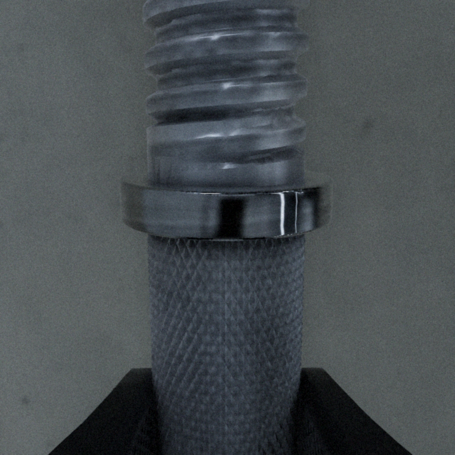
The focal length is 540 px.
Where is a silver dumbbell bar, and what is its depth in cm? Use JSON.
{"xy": [214, 305], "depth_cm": 7.6}
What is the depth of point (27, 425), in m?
0.171
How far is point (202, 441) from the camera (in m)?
0.082
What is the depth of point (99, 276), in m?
0.166
